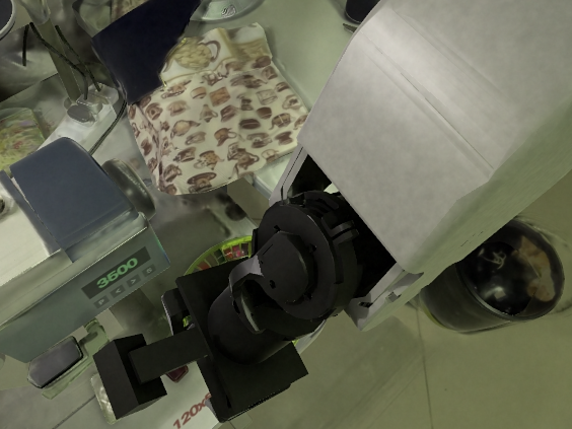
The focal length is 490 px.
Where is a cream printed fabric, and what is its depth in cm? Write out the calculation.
Location: (237, 54)
Endpoints: (158, 71), (266, 40)
Size in the image = sqrt((266 - 158)^2 + (71 - 40)^2) = 112 px
Actual size: about 15.9 cm
Distance from the camera = focal length * actual size / size in the image = 490 * 15.9 / 112 = 69.6 cm
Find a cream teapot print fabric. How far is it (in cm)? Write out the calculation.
Location: (184, 144)
Endpoints: (144, 158), (295, 91)
Size in the image = sqrt((295 - 144)^2 + (158 - 91)^2) = 165 px
Actual size: about 21.9 cm
Distance from the camera = focal length * actual size / size in the image = 490 * 21.9 / 165 = 65.0 cm
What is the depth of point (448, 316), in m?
1.218
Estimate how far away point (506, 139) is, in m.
0.171
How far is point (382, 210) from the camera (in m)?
0.213
